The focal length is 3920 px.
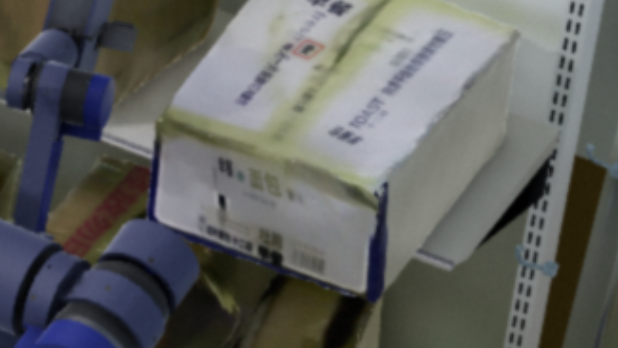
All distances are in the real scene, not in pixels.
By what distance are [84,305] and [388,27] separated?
837 mm

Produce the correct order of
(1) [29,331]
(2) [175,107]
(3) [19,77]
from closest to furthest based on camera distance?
(1) [29,331] → (3) [19,77] → (2) [175,107]

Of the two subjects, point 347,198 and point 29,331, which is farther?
point 347,198

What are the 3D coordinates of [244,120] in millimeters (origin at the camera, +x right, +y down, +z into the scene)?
(-68, -56, 4118)

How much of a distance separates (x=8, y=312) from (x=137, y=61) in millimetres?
827

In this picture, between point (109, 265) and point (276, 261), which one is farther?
point (276, 261)

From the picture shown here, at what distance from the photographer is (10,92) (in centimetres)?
387.7

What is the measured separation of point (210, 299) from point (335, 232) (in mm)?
527

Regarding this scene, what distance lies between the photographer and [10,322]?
358.2 centimetres

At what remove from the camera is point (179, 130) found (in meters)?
4.105

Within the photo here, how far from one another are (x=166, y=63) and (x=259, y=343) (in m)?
0.349

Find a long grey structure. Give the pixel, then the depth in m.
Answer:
[607,213], 4.402 m

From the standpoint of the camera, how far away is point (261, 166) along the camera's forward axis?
13.400 ft

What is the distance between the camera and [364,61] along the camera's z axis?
166.36 inches

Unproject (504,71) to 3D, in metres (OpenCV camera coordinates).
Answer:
(0.215, -0.113, 4.312)

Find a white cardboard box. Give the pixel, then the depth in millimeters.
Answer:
(253,160), 4084 millimeters

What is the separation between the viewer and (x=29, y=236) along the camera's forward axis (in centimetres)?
359.9

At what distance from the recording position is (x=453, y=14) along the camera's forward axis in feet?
14.188

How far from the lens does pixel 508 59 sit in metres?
4.313
